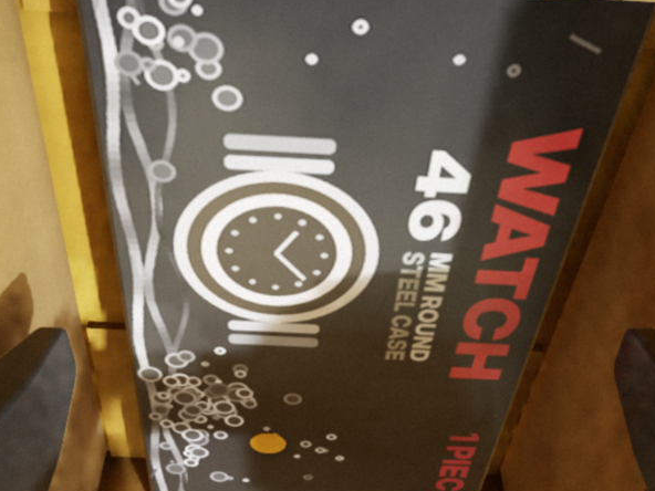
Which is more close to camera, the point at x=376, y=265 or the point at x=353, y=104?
The point at x=353, y=104.
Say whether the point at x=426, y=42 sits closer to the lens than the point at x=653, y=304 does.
Yes.
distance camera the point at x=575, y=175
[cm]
13.9 cm.
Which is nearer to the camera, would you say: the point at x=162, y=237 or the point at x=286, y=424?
The point at x=162, y=237.
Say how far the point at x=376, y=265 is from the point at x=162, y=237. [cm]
3.9 cm.
